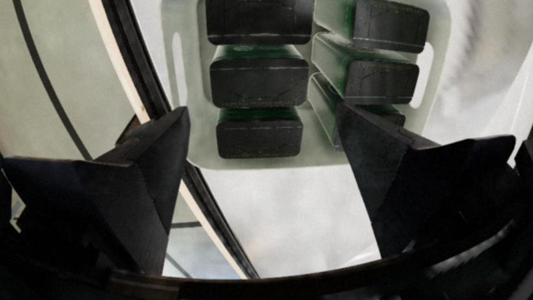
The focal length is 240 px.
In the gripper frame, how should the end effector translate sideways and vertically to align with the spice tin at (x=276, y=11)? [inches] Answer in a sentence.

To center the spice tin at (x=276, y=11) on the tool axis, the gripper moves 0.3 inches to the right and 1.8 inches up.

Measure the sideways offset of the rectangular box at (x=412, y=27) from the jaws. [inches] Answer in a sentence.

Relative to the jaws, the side-to-side position of the rectangular box at (x=412, y=27) is 3.8 inches to the right.

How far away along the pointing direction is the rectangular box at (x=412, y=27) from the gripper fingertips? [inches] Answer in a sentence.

The forward offset of the rectangular box at (x=412, y=27) from the gripper's fingertips along the gripper's axis is 1.3 inches.

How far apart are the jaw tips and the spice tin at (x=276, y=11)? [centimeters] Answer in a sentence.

The spice tin at (x=276, y=11) sits 5.6 centimeters from the gripper's fingertips.

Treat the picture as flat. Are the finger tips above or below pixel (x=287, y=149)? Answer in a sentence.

The finger tips appear above pixel (x=287, y=149) in the picture.

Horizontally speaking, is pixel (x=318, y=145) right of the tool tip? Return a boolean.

true

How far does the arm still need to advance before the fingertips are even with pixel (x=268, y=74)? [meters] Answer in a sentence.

In the pointing direction, the distance still to close between the jaws and pixel (x=268, y=74) is 0.034 meters.

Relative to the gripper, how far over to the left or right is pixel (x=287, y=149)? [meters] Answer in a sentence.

I need to move sideways to line up with pixel (x=287, y=149), and the move is 0.021 meters to the right.

